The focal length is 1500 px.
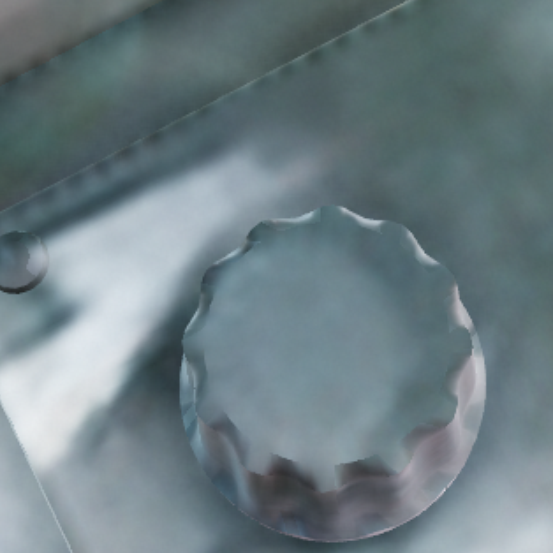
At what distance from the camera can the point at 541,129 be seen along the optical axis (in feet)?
0.466

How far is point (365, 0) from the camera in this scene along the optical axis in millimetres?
165

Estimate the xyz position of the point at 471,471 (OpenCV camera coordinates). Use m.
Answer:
(0.017, 0.017, 0.134)

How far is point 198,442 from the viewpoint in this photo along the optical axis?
13.2 cm

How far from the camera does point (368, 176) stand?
0.142 metres

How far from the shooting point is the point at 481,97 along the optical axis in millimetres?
143

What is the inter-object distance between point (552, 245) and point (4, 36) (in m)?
0.062

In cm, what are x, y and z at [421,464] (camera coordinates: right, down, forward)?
(1.2, 1.5, 12.2)

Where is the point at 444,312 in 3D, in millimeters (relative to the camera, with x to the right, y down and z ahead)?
(13, 3, 116)

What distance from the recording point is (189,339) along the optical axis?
0.118 meters

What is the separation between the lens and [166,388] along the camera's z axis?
138mm

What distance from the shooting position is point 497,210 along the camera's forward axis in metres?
0.140

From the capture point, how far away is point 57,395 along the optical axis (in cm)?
13.8
